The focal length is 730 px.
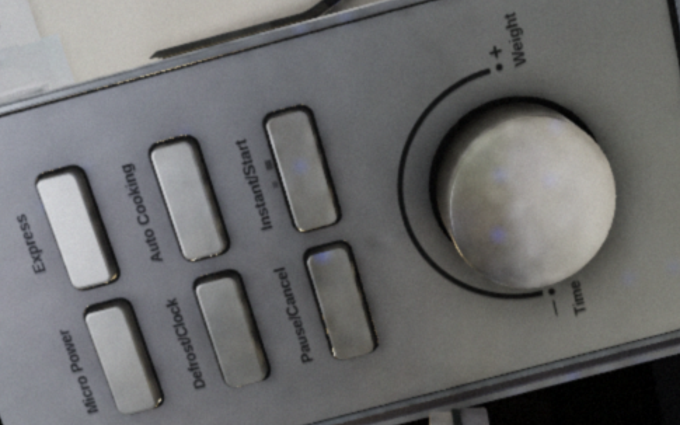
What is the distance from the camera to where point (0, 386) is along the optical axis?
0.151m

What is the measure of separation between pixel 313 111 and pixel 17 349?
7.4 centimetres

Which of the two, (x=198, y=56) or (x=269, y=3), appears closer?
(x=198, y=56)

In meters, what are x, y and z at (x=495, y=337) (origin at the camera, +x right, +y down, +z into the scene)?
(0.031, 0.024, 0.144)

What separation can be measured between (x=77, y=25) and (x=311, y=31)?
35.6cm

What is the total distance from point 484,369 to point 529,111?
0.175ft

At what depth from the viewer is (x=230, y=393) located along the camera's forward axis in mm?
149

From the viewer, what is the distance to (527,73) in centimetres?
13.0

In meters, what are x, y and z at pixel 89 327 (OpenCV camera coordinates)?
(-0.047, 0.021, 0.145)

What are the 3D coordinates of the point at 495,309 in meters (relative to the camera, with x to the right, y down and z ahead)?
(0.030, 0.019, 0.142)

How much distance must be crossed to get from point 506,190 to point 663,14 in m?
0.044

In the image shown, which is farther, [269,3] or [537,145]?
[269,3]

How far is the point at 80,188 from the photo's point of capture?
13.7 cm

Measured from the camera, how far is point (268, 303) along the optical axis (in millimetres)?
144

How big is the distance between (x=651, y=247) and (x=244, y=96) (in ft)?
0.269

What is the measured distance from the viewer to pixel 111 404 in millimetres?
151

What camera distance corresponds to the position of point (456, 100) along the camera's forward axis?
0.132 m

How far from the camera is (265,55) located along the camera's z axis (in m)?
0.131

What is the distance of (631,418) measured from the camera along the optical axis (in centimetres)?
14.7

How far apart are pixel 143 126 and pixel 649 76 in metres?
0.093
